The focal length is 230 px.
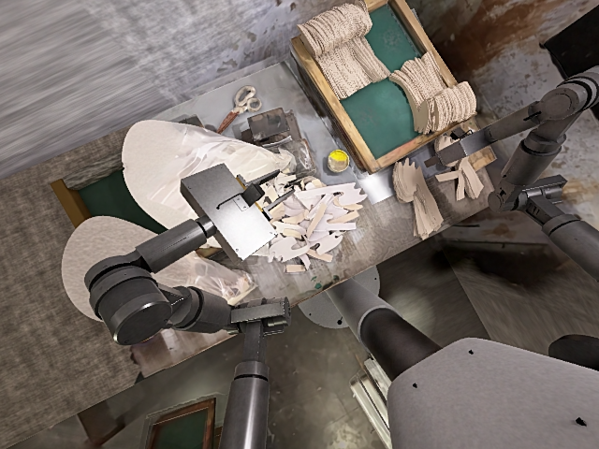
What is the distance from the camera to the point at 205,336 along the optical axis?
2.467 ft

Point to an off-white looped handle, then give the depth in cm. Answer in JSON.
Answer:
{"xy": [231, 114], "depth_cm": 75.2}

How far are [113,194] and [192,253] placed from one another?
348mm

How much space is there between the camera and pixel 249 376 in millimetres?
415

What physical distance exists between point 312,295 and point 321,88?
68.8cm

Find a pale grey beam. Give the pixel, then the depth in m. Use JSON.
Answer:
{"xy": [369, 411], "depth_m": 1.539}

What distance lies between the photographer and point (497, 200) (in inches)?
25.54

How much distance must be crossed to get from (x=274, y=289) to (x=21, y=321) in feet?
2.68

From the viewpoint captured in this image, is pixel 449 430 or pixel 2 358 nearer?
pixel 449 430

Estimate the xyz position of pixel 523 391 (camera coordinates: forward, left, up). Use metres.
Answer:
(0.287, -0.286, -0.213)

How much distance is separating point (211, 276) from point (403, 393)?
1.743ft

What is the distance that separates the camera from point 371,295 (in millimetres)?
817

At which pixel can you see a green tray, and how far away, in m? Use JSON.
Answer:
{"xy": [381, 108], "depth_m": 0.770}

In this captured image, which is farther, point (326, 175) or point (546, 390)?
point (326, 175)

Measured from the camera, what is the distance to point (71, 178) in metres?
0.69

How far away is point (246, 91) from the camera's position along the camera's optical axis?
777 mm

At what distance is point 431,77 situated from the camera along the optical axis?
748 millimetres

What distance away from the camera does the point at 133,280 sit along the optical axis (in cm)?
26.8

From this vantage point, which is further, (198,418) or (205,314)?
(198,418)

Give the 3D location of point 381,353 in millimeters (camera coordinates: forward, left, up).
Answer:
(555, -202, -317)
